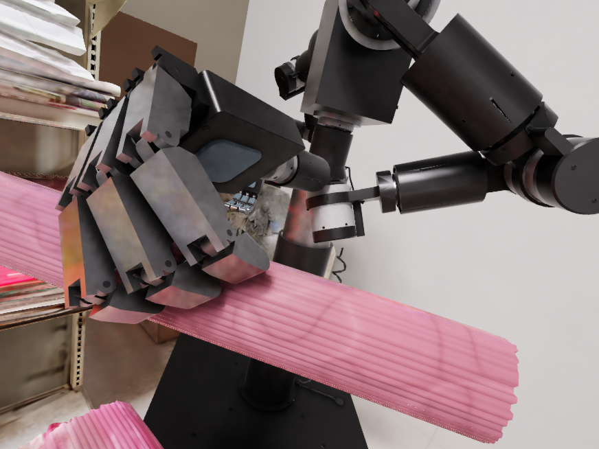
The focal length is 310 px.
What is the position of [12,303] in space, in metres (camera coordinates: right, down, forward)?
(-0.607, 0.167, 0.641)

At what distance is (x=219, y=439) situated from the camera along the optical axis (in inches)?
31.48

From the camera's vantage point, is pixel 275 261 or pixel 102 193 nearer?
pixel 102 193

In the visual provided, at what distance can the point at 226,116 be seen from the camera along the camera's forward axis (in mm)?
207

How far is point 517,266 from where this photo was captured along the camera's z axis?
1.38 meters

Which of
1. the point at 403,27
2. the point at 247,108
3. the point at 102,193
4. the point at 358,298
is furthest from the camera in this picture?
the point at 403,27

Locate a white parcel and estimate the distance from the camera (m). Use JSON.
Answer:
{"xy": [38, 27], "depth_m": 0.506}

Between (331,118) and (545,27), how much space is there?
1.23 metres

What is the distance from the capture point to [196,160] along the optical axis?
0.17 meters

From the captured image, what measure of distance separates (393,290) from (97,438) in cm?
168.2

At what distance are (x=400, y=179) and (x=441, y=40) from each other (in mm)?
161

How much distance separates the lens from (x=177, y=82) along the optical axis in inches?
7.23

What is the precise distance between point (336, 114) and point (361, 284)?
53.32 inches

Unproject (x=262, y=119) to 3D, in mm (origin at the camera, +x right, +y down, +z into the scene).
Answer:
(-30, -83, 245)

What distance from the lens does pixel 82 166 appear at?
0.18 metres

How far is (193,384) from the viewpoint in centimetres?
94.3

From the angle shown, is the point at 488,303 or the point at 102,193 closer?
the point at 102,193

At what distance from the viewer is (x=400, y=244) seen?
171.8cm
